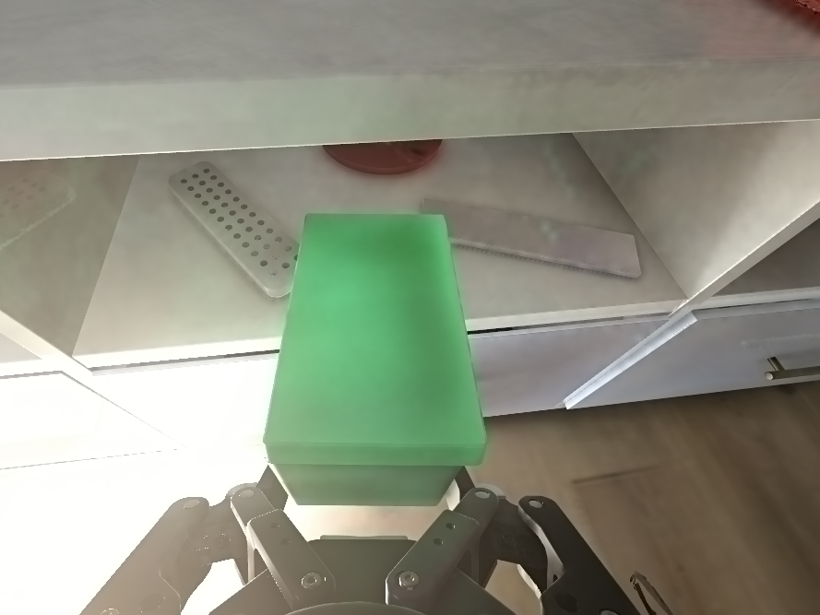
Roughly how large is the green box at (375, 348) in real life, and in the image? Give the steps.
True span ≈ 15.3 cm
Edge pixels: (374, 506), (377, 214)
Span in pixels = √((377 - 374)² + (506 - 214)²) = 292 px
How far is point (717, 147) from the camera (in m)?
0.300
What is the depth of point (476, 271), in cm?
34.7
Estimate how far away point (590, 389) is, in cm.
51.2
